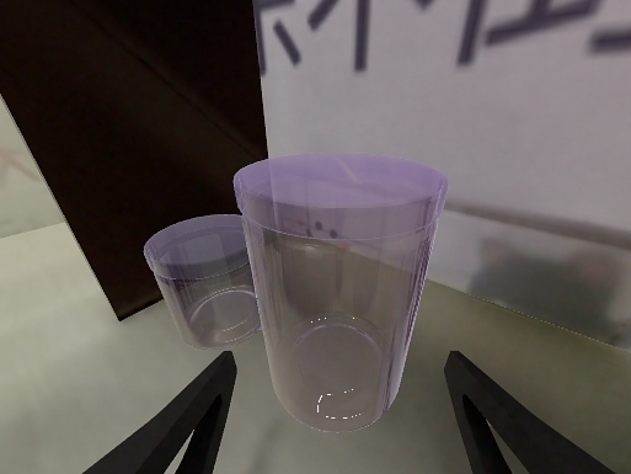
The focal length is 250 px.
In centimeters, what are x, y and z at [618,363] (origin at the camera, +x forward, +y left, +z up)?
(16.9, -23.3, -9.8)

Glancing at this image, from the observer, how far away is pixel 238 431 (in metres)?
0.150

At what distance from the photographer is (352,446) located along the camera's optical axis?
13.9 cm

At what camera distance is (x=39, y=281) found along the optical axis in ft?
0.966

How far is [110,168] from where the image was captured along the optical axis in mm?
201

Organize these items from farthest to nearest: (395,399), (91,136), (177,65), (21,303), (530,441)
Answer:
(21,303) > (177,65) > (91,136) > (395,399) > (530,441)

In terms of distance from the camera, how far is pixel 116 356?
203 millimetres

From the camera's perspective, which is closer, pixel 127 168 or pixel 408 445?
pixel 408 445

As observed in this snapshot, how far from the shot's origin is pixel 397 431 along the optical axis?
0.143m

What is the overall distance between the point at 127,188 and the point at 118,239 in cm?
4.2

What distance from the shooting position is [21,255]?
34.6 cm

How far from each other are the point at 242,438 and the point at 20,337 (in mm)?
218

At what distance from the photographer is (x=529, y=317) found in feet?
0.699

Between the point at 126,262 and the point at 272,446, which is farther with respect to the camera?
the point at 126,262

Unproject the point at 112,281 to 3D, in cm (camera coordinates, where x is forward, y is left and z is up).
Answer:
(22.2, 16.6, -3.8)

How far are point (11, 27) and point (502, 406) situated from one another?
0.288 meters

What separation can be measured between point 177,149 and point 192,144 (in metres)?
0.014
